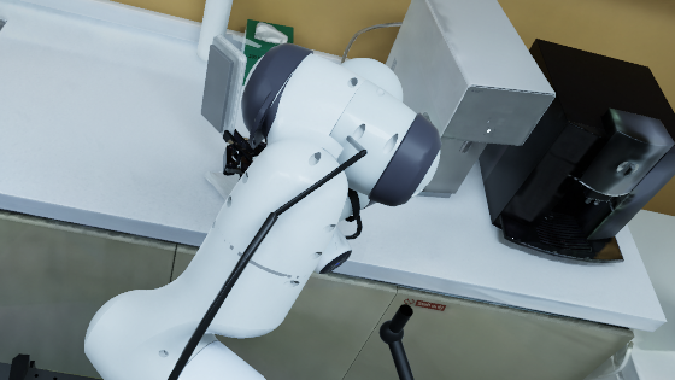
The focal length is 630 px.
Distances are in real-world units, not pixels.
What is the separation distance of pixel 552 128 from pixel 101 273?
0.97m

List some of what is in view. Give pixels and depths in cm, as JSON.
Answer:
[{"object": "grey rectangular slab", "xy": [224, 68], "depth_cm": 117.6}, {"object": "white paper roll", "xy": [219, 22], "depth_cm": 148.4}]

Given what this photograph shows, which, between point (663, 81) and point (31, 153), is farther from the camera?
point (663, 81)

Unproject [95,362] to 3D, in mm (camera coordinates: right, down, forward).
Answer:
(-259, 185, 665)

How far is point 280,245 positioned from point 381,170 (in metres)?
0.13

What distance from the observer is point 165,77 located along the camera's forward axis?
1.48 meters

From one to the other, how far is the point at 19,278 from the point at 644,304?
136.1 cm

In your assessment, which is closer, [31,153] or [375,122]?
[375,122]

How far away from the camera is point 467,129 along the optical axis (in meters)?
1.17

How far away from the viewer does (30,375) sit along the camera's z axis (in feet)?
3.30

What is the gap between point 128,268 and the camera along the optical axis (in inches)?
51.56

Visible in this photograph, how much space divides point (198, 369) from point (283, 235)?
185 millimetres

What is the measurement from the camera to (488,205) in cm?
148.1

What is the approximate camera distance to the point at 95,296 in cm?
138.4

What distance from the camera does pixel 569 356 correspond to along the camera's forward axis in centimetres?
153.6

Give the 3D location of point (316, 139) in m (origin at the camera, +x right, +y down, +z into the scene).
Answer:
(-0.021, -0.049, 0.613)

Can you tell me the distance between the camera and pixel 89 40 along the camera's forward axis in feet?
4.89

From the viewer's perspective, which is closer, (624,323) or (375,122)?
(375,122)
